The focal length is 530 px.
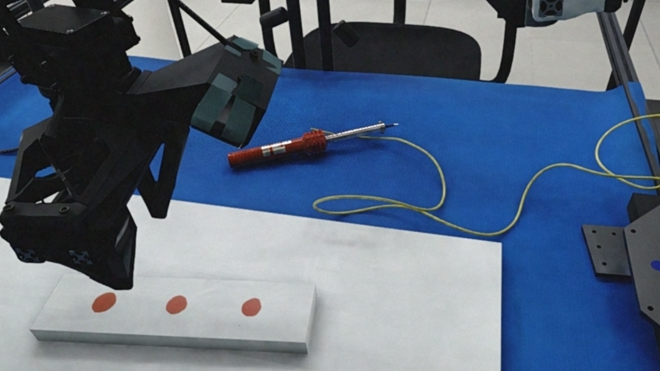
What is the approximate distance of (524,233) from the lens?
49.9 cm

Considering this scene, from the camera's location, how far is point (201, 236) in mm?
506

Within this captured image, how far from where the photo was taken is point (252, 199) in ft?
1.85

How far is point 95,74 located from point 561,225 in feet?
1.40

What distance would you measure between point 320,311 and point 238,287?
2.76 inches

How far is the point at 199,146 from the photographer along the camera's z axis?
2.103 ft

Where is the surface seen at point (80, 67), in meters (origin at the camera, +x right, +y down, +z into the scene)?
(-0.127, -0.060, 0.272)

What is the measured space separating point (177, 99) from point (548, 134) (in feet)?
1.55

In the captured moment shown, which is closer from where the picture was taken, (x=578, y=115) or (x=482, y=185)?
(x=482, y=185)

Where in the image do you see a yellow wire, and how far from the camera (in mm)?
[606, 171], 518 mm

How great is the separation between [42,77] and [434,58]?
111.4cm

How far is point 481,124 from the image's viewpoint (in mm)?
634

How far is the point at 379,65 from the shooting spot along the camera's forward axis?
4.157 feet

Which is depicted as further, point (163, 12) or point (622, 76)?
point (163, 12)

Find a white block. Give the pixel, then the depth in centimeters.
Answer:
(280,311), 41.7 centimeters

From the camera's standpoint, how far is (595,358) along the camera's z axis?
1.313 feet

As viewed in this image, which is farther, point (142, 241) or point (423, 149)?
point (423, 149)

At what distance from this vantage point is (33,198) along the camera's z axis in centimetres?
29.3

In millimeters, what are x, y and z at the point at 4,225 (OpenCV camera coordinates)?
(-169, 21, 282)

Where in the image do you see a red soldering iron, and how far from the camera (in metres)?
[275,151], 0.598 metres
